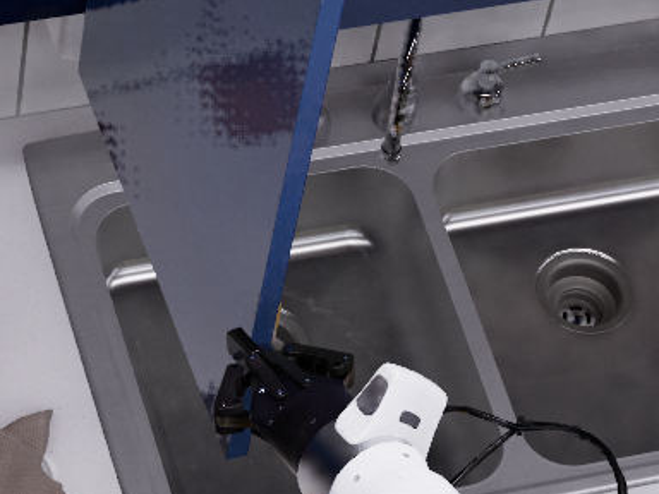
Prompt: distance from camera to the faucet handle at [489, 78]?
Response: About 4.23 metres.

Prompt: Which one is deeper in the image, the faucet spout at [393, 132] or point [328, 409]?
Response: The faucet spout at [393, 132].

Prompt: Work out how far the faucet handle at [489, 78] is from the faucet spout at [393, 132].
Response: About 0.32 metres.

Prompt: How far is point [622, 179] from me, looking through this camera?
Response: About 4.39 metres.

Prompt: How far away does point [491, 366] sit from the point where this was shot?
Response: About 4.09 metres.

